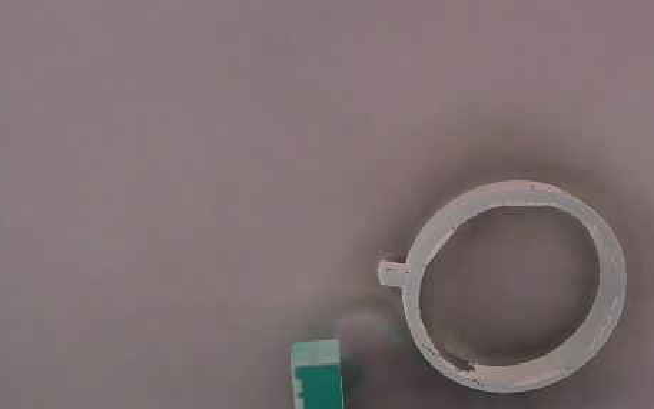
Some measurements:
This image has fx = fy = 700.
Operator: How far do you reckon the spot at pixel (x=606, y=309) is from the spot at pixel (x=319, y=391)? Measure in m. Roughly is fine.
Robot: Roughly 0.06 meters.
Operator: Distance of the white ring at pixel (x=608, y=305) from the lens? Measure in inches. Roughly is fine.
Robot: It's about 5 inches away.
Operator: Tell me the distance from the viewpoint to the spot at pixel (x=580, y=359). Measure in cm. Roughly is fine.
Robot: It's roughly 13 centimeters from the lens.
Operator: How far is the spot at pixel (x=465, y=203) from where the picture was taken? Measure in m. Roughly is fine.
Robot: Around 0.13 meters.
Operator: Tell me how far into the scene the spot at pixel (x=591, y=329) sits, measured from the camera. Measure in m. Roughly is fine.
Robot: About 0.14 meters.
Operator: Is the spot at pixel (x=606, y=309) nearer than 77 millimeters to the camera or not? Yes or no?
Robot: No.
